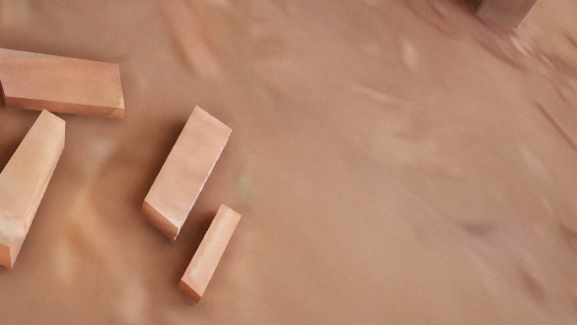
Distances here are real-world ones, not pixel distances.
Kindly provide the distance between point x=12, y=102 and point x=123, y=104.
31 millimetres
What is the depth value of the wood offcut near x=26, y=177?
135 millimetres
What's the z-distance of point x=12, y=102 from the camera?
158 millimetres
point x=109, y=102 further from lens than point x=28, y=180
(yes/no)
Yes
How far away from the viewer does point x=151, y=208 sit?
149 millimetres
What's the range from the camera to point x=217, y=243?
152 millimetres
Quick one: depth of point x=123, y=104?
170 millimetres
